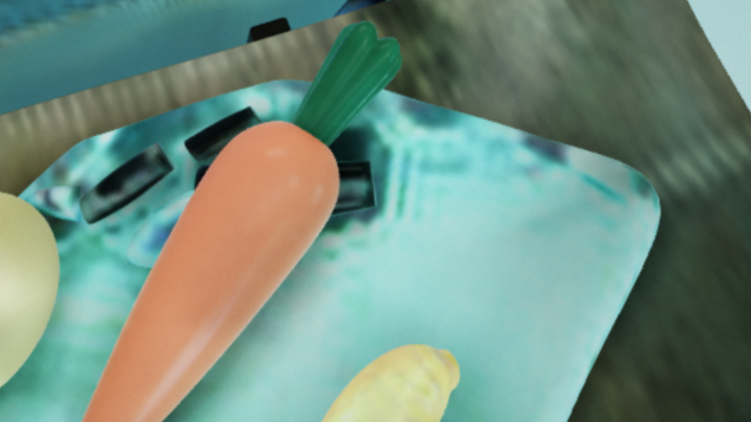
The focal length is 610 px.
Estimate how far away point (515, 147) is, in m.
0.17
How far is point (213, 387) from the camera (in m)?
0.15
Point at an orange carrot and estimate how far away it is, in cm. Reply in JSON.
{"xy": [247, 224], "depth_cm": 13.0}
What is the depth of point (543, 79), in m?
0.19
